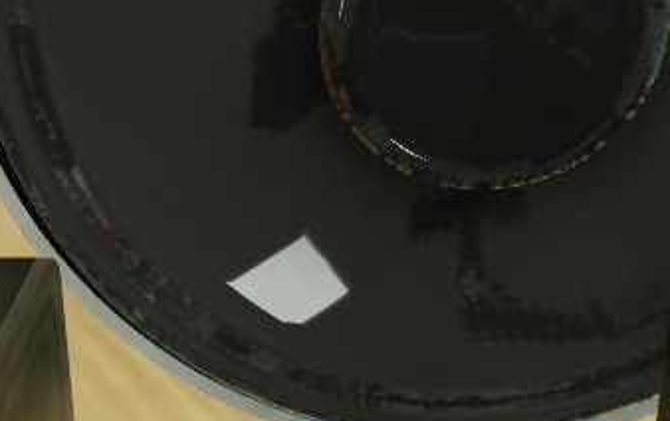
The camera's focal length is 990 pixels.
which of point x=76, y=414 and point x=224, y=96 does the camera see from farther away
Tell me briefly.
Point x=76, y=414 lies farther out.

Find which of point x=528, y=44 and point x=26, y=195 lies farther from the camera. Tell me briefly.
Farther: point x=26, y=195

By what amount is point x=147, y=36 deeper than point x=395, y=138? Tell me briefly.
It's 2.0 centimetres farther away.

Quick one: depth of point x=282, y=362? Tell me briefly.
12.5 centimetres.

